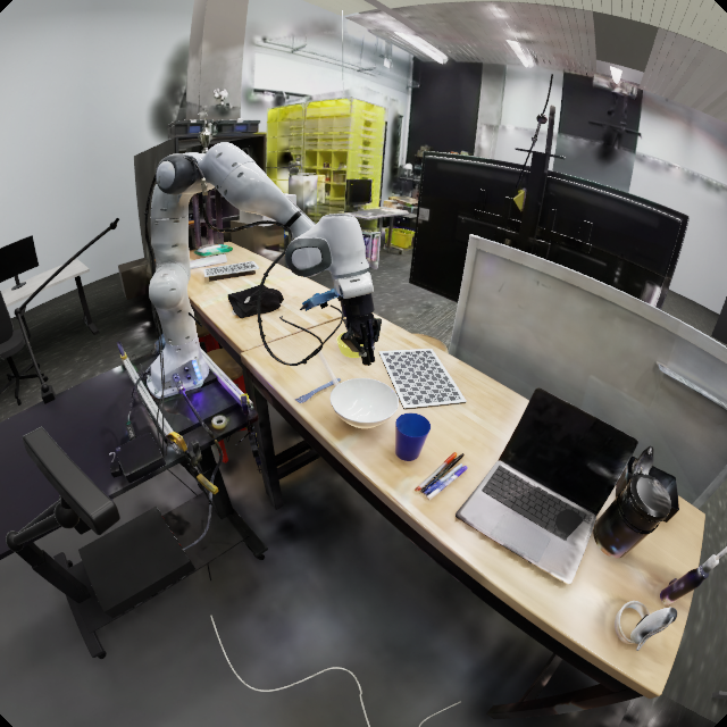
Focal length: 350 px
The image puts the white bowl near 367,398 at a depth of 96.0 cm.
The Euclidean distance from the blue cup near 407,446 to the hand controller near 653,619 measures 67.8 cm.
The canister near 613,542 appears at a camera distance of 55.7 cm.
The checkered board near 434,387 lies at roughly 106.1 cm from the camera.
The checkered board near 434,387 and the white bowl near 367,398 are 23.3 cm apart.
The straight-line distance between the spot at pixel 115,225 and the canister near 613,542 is 192.9 cm.
